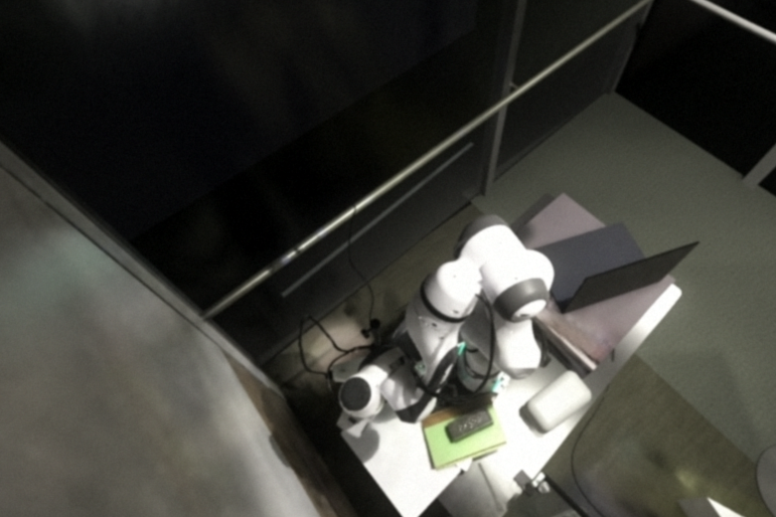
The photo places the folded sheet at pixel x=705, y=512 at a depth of 6.1 ft.
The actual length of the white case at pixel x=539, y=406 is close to 0.6 ft.
